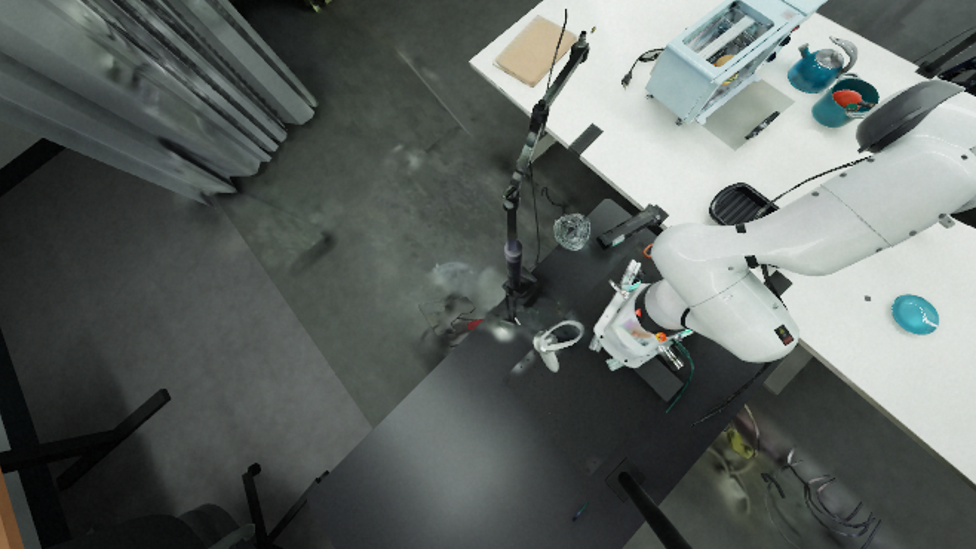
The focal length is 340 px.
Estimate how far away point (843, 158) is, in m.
0.996
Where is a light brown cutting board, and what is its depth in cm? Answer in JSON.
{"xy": [543, 34], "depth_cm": 124.7}
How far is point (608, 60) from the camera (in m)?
1.194
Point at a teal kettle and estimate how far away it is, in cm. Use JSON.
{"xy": [809, 71], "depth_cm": 102.8}
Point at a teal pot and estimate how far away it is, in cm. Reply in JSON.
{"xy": [828, 112], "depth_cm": 98.9}
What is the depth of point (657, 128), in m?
1.098
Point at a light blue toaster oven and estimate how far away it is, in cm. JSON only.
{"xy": [680, 86], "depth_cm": 99.3}
